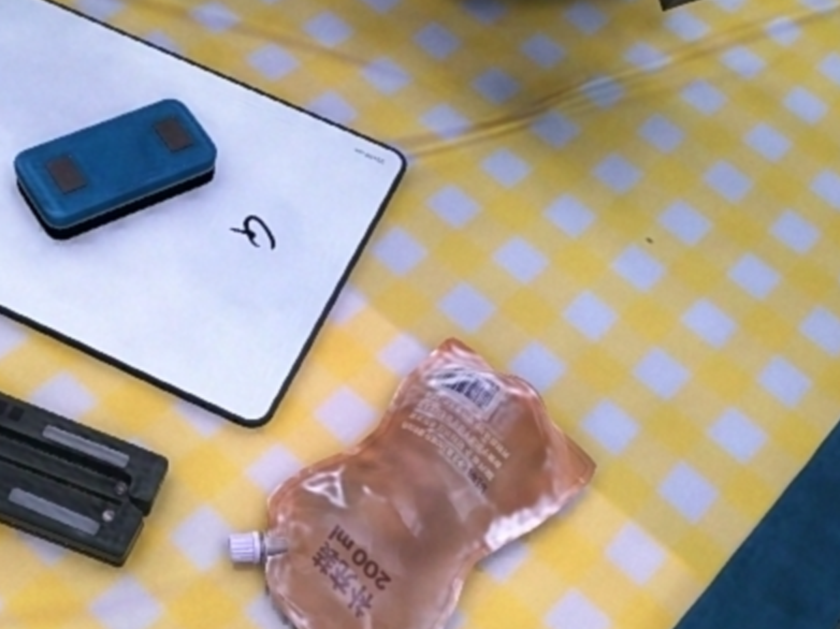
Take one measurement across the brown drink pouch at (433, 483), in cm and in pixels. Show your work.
Physical size ≈ 18.6 cm
Edges: (295, 626), (531, 383)
Size in pixels = √((531 − 295)² + (626 − 383)²) = 339 px
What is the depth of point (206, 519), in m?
0.56
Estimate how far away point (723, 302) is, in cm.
67.6
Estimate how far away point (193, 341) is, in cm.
60.6
